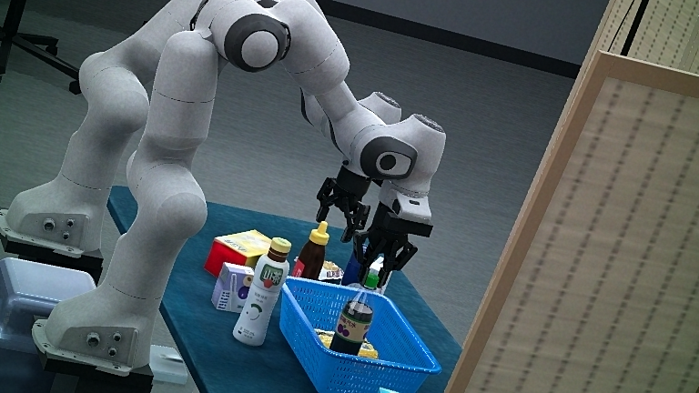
proximity winner the point at (509, 336) vs the dark soda bottle at (359, 323): the point at (509, 336)
the point at (671, 195) z-depth: 3.0 metres
relative depth the dark brown squeeze bottle at (307, 256) wrt the point at (597, 90): 1.4 metres
camera range to the white drink bottle at (256, 324): 3.9 metres
the dark soda bottle at (359, 323)–the white drink bottle at (256, 324) distance: 0.2 metres
sensor-to-point at (172, 185) distance: 3.5 metres
the point at (85, 381)/the point at (698, 110) closer to camera: the point at (698, 110)
